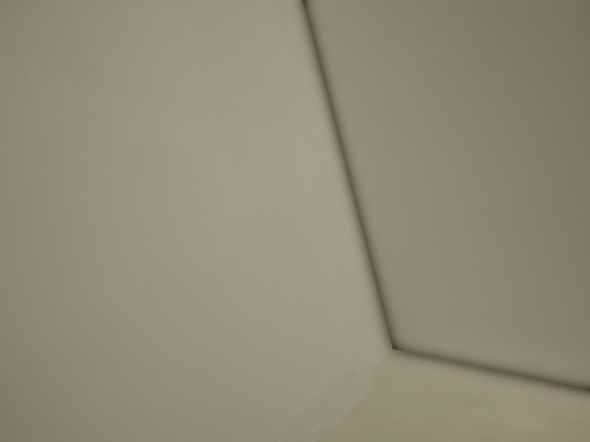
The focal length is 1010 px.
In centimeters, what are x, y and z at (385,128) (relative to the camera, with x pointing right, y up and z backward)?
(3.2, 3.3, -36.1)

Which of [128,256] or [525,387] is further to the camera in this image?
[525,387]

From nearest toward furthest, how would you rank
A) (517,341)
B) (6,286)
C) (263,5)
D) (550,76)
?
(6,286)
(550,76)
(263,5)
(517,341)

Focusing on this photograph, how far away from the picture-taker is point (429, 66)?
33.6 centimetres

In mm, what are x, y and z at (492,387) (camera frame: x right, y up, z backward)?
(73, -61, -372)

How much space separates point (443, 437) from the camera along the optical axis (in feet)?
1.158

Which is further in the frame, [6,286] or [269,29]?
[269,29]

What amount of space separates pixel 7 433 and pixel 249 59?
14.4 cm

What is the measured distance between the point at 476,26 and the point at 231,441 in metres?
0.162

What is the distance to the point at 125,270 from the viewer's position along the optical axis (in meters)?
0.311

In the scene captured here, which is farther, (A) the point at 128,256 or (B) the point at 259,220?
(B) the point at 259,220

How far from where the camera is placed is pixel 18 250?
283 mm

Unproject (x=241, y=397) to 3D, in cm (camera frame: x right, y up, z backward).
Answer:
(-1.9, -6.2, -35.3)

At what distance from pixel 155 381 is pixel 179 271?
36 mm

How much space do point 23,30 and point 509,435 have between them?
205mm

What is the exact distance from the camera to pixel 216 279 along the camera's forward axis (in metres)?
0.339

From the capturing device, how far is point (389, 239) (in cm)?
38.6

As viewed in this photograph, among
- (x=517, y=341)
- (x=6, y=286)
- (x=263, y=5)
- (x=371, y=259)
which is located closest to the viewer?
(x=6, y=286)

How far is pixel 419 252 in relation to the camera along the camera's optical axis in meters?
0.379

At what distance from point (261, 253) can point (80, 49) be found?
3.96 inches

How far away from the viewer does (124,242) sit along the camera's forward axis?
0.310 metres

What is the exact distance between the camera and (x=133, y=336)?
316 mm
